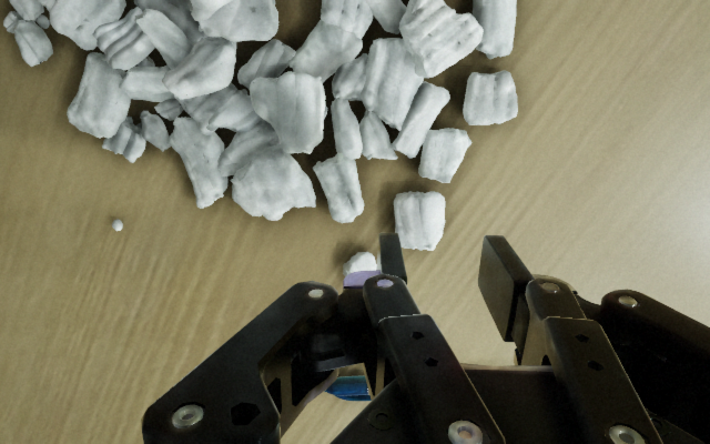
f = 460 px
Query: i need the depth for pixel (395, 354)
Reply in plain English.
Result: 0.093m from the camera.
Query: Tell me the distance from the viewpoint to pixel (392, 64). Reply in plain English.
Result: 0.189m from the camera.
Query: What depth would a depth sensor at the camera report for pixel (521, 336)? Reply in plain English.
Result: About 0.132m from the camera.
